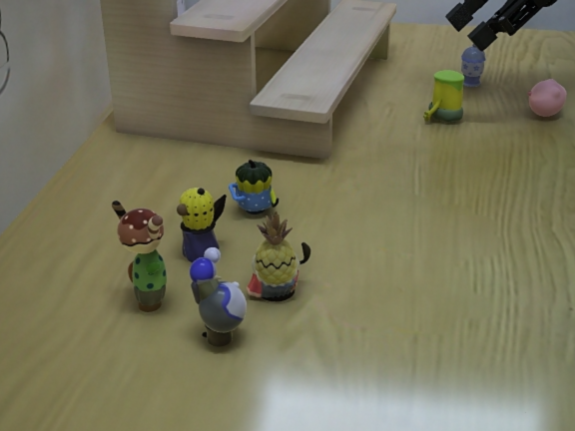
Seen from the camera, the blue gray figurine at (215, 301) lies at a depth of 48 centimetres.
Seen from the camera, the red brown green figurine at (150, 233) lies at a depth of 49 centimetres.
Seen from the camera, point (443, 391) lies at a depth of 47 centimetres.
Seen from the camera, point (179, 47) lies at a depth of 70 centimetres.
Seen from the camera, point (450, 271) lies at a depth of 56 centimetres.
